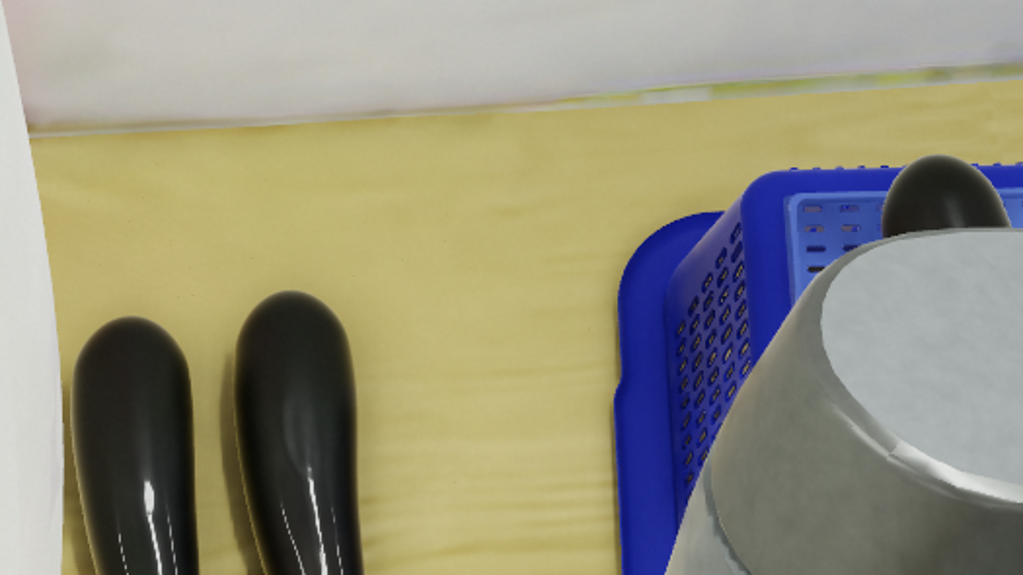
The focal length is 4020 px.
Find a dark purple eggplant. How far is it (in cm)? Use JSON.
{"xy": [273, 421], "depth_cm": 134.9}
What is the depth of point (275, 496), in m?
1.344
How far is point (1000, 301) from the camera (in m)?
0.799
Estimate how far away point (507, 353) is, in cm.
140.3
